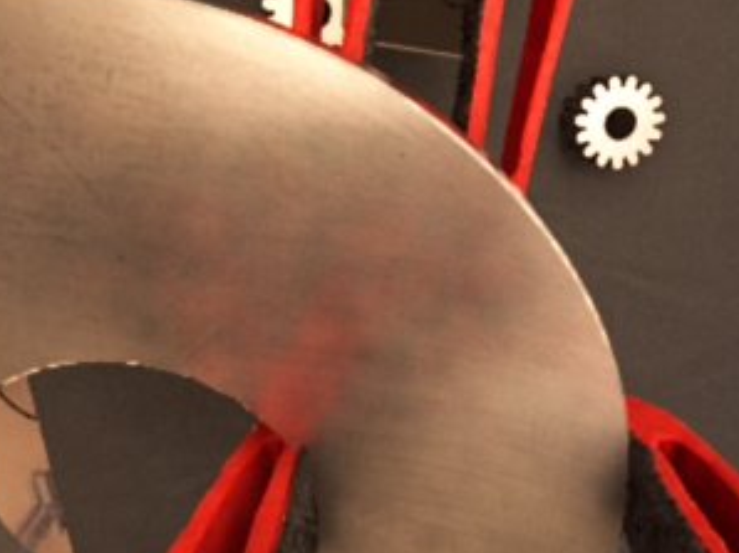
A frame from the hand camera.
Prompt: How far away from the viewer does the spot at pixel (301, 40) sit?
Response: 6.3 centimeters

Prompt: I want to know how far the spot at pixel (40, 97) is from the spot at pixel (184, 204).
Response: 1.8 centimeters

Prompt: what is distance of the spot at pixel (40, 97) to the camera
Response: 6.7 centimeters

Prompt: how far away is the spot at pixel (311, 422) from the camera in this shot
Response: 8.2 centimeters

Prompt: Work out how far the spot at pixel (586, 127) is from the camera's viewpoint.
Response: 27.9 centimeters

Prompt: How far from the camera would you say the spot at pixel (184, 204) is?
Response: 7.1 centimeters

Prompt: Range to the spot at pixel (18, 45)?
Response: 6.5 centimeters

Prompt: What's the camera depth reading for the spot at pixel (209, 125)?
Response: 6.7 centimeters

